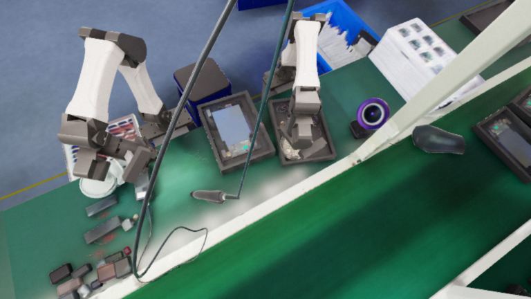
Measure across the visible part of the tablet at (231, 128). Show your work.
Physical size ≈ 15.8 cm
Edge pixels: (212, 136), (250, 122)
Apparent size = √((250 − 212)² + (136 − 122)²) = 40 px
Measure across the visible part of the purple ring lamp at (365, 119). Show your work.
Physical size ≈ 18.7 cm
Edge pixels: (351, 132), (385, 102)
Apparent size = √((385 − 351)² + (132 − 102)²) = 45 px
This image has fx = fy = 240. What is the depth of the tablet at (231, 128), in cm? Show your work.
Depth = focal length × physical size / apparent size = 240 × 15.8 / 40 = 94.8 cm
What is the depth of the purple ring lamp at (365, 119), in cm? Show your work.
Depth = focal length × physical size / apparent size = 240 × 18.7 / 45 = 99.7 cm
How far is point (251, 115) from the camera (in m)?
0.96
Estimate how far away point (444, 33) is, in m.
1.30
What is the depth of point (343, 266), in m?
0.81
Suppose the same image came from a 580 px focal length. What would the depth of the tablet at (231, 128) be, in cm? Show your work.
Depth = focal length × physical size / apparent size = 580 × 15.8 / 40 = 229.1 cm
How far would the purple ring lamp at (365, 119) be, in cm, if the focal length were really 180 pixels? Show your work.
Depth = focal length × physical size / apparent size = 180 × 18.7 / 45 = 74.8 cm
